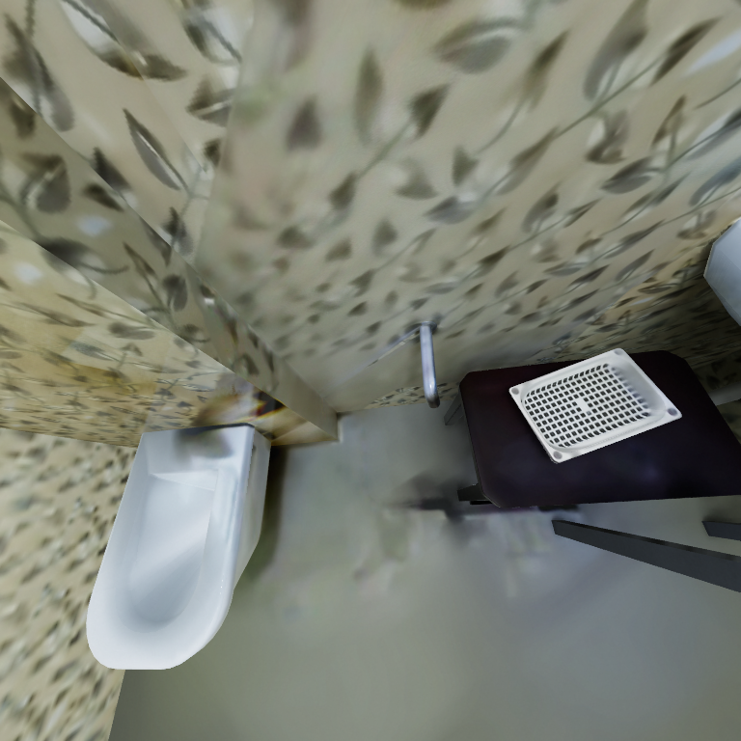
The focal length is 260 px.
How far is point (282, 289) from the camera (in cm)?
46.9
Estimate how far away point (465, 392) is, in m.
0.64
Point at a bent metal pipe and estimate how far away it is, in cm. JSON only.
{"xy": [429, 367], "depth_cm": 55.7}
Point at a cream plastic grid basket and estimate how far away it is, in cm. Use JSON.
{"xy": [588, 389], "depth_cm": 59.5}
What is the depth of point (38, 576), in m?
0.74
